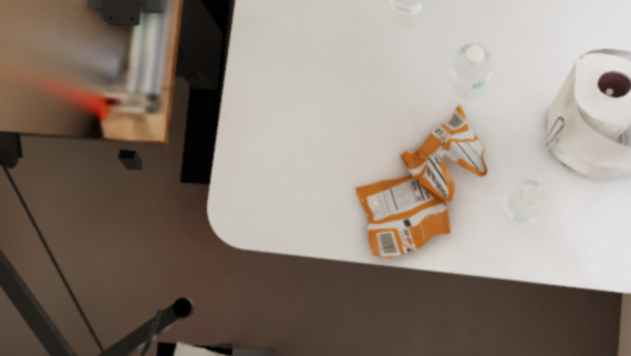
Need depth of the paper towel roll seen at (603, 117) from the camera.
4.6 ft
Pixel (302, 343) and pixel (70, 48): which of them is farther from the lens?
pixel (302, 343)
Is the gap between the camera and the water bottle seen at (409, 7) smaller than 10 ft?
yes
